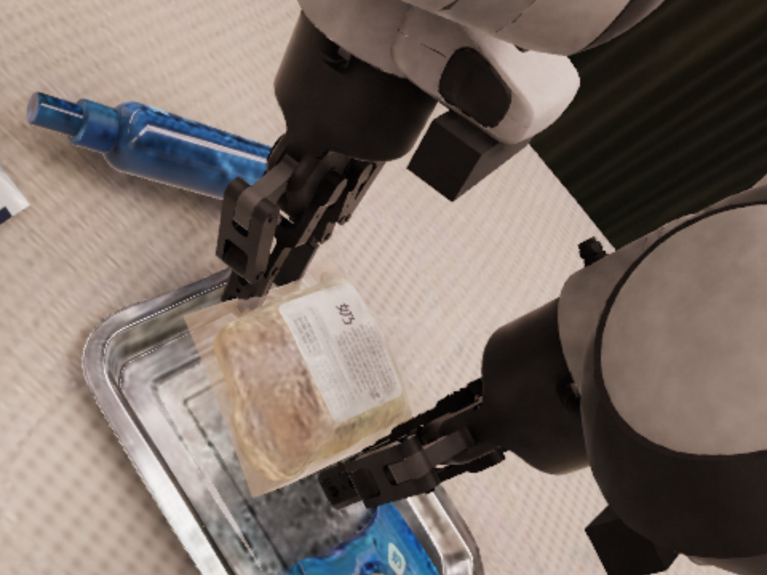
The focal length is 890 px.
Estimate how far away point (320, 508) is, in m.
0.520
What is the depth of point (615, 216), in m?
1.262
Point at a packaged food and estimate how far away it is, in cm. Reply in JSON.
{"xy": [326, 398], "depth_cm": 46.6}
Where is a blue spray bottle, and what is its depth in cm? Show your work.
Pixel: (136, 138)
Endpoints: (157, 181), (176, 115)
Size in the image = sqrt((176 - 157)^2 + (181 - 115)^2) = 69 px
Real size ≈ 4.0 cm
Distance from the camera = focal length * real size / size in the image = 890 * 4.0 / 69 = 51.6 cm
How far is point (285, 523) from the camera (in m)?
0.500
